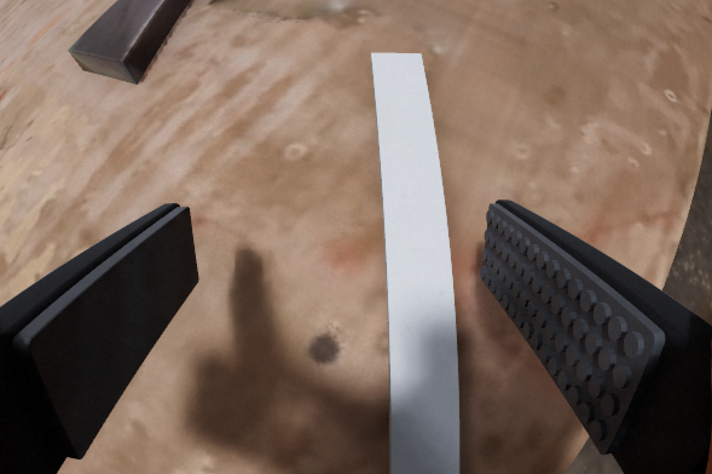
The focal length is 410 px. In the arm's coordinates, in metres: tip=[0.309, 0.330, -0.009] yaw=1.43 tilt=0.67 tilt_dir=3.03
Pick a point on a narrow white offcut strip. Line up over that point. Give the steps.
Narrow white offcut strip: at (421, 198)
Where the gripper would land: (340, 258)
Error right in the picture ~ 0.028 m
Error up in the picture ~ 0.018 m
Picture right, in the arm's axes = (cos(yaw), sin(yaw)) = (cos(1.43), sin(1.43)) = (0.140, 0.990)
Picture up, in the arm's axes = (-sin(yaw), cos(yaw)) = (-0.990, 0.140)
Move = error right * picture right + error up * picture up = 0.028 * (0.140, 0.990) + 0.018 * (-0.990, 0.140) = (-0.014, 0.030) m
Goal = tip + move = (0.309, 0.330) + (-0.014, 0.030) = (0.295, 0.360) m
Distance to move = sqrt((-0.014)**2 + 0.030**2) = 0.033 m
Lined up already (within 0.02 m)? 0.033 >= 0.02, so no
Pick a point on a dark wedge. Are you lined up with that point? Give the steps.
Dark wedge: at (151, 15)
Where the gripper would land: (340, 258)
Error right in the picture ~ -0.085 m
Error up in the picture ~ 0.118 m
Picture right, in the arm's axes = (cos(yaw), sin(yaw)) = (cos(1.43), sin(1.43)) = (0.140, 0.990)
Picture up, in the arm's axes = (-sin(yaw), cos(yaw)) = (-0.990, 0.140)
Move = error right * picture right + error up * picture up = -0.085 * (0.140, 0.990) + 0.118 * (-0.990, 0.140) = (-0.129, -0.068) m
Goal = tip + move = (0.309, 0.330) + (-0.129, -0.068) = (0.180, 0.262) m
Distance to move = sqrt((-0.129)**2 + (-0.068)**2) = 0.146 m
Lined up (within 0.02 m)? 0.146 >= 0.02, so no
